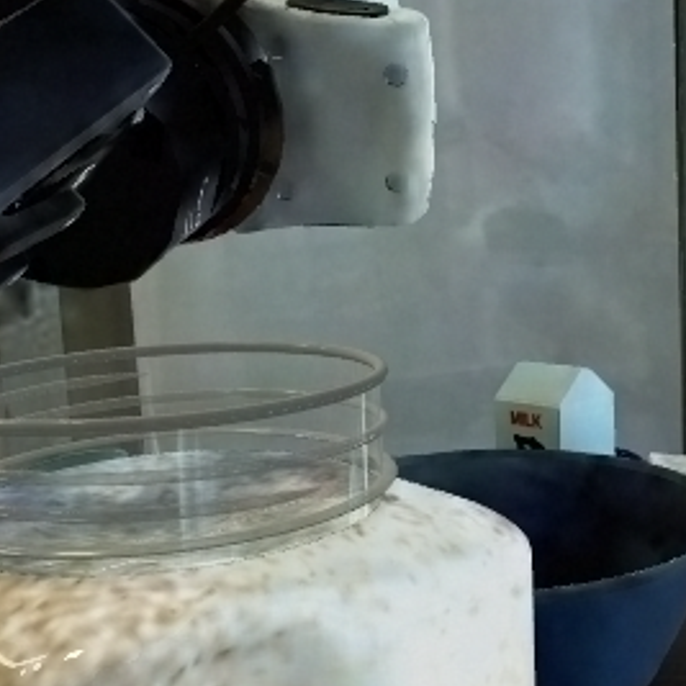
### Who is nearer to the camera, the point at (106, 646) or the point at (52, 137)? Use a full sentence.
Between the point at (106, 646) and the point at (52, 137), the one that comes first in depth is the point at (106, 646).

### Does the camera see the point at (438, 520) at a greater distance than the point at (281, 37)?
no

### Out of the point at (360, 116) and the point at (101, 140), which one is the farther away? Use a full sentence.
As for the point at (360, 116) and the point at (101, 140), the farther away is the point at (360, 116).

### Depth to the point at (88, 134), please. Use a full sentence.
From the lens, the point at (88, 134) is about 23.5 centimetres away.

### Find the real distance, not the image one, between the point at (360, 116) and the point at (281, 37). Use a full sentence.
The point at (360, 116) and the point at (281, 37) sit about 3.2 centimetres from each other.

